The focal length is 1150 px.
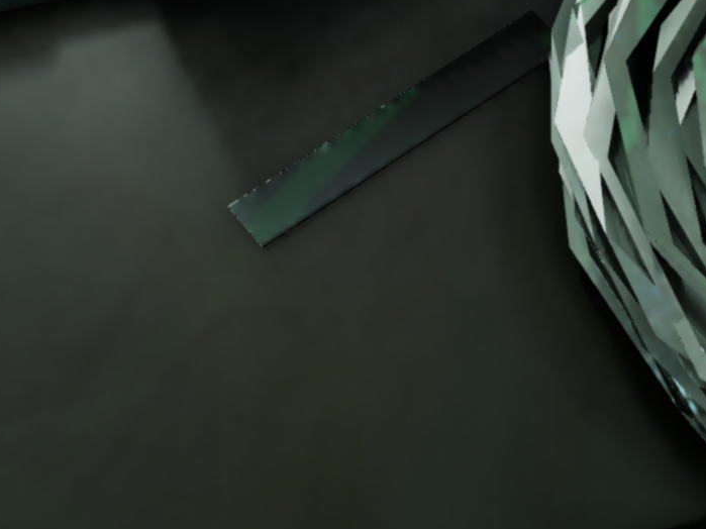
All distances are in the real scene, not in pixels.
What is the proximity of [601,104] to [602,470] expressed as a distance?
3.16 inches

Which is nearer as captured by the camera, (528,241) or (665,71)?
(665,71)

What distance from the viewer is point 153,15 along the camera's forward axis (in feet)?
0.891

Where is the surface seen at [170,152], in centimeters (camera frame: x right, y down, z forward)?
(-4.2, -2.6, 26.5)

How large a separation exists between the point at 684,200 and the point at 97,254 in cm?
12.7

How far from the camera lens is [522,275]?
0.261 meters

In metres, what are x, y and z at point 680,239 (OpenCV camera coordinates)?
(0.064, -0.005, 0.227)

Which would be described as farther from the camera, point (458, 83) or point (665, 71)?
point (458, 83)

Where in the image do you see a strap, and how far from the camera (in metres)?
(534, 37), 0.272 metres

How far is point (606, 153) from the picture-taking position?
230 mm

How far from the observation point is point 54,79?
26.8cm

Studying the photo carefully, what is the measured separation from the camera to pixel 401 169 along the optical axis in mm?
266

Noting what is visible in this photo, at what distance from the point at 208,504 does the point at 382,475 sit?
3.8cm

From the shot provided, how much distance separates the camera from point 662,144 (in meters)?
0.226

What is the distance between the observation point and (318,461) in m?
0.251

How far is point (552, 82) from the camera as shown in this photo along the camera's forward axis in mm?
239

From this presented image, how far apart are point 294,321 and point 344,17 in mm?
74
